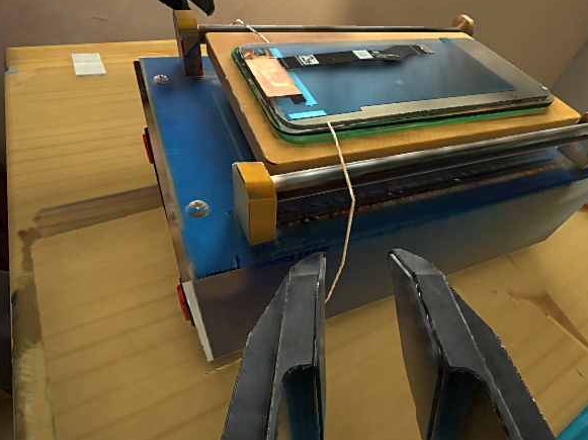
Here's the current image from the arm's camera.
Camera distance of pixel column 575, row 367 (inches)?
About 8.0 inches.
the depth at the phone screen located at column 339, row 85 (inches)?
Around 6.2 inches.
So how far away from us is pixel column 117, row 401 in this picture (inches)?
6.7 inches or so.
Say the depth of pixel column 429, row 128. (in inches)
6.1 inches.
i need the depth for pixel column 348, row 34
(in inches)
Its depth is about 8.4 inches.
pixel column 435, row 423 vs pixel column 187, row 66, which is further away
Pixel column 187, row 66, it's more distant.
